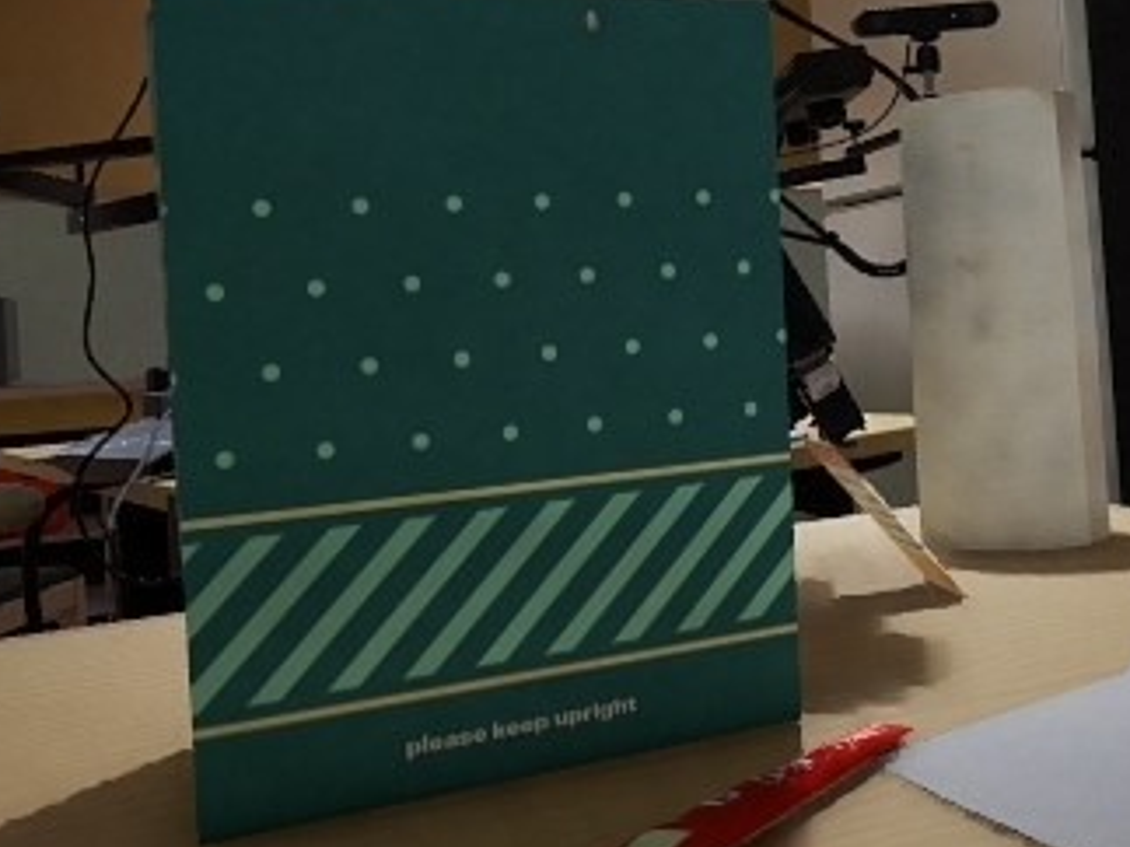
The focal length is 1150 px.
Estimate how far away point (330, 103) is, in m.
0.370
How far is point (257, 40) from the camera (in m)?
0.363
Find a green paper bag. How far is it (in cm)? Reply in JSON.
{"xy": [481, 519], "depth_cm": 38.6}
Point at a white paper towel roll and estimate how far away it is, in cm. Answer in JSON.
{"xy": [991, 386], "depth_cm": 70.8}
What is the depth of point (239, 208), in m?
0.361
